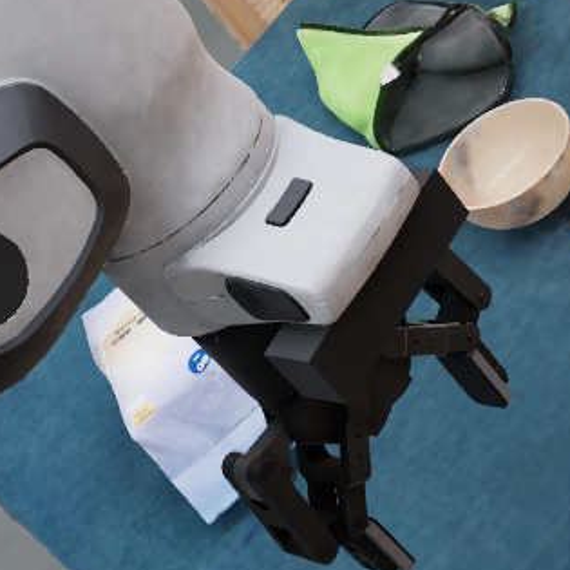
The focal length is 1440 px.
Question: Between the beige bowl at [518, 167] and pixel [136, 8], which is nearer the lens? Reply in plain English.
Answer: Pixel [136, 8] is the nearer one.

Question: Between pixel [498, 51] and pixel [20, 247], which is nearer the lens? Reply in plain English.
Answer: Pixel [20, 247] is the nearer one.

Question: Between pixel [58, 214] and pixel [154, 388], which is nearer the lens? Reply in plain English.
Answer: Pixel [58, 214] is the nearer one.

